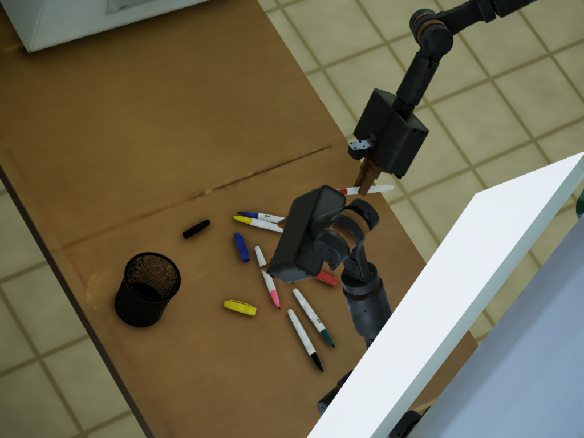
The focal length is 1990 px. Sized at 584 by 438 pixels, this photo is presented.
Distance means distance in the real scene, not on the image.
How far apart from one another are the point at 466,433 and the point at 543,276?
27.4 centimetres

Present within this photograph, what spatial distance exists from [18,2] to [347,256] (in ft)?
2.76

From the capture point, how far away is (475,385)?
2320 millimetres

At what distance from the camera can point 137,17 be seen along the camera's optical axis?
11.464 feet

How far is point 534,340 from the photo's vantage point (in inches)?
85.68

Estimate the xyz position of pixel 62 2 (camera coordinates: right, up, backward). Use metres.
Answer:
(-0.383, 0.361, -3.324)

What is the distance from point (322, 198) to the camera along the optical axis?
306.0 centimetres

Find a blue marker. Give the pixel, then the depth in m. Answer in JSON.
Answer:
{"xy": [246, 214], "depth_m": 3.396}

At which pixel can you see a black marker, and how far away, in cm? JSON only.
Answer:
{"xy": [311, 352], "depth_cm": 329.2}

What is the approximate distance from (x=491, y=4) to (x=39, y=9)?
74.8 centimetres

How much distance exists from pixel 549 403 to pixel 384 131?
3.754 feet

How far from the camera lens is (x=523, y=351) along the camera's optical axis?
2.20 m

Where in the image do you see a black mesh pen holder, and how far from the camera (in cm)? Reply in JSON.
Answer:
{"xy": [130, 301], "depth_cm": 318.0}

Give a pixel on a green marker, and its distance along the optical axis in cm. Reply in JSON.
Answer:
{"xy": [305, 303], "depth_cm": 333.6}

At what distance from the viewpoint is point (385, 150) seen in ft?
10.69

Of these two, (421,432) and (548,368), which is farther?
(421,432)

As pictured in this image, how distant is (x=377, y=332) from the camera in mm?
3019

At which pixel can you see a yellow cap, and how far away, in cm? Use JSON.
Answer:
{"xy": [244, 310], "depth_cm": 329.6}

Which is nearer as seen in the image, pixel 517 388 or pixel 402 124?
pixel 517 388

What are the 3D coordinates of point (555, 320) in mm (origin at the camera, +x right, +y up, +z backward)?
(282, -109, -2131)

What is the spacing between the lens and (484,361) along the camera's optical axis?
90.91 inches

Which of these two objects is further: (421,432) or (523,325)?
(421,432)
